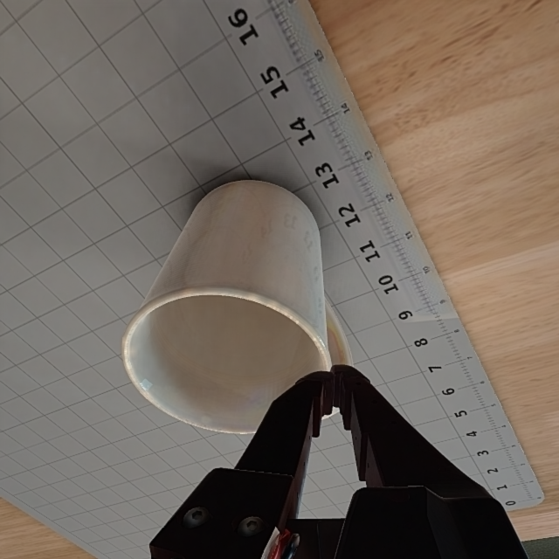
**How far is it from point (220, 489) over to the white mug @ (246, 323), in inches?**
6.5 in

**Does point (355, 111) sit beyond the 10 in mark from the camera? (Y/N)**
N

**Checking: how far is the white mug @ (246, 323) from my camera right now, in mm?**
255 mm

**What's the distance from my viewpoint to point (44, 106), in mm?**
231 mm

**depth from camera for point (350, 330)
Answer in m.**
0.300 m

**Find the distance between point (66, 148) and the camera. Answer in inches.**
9.6 in

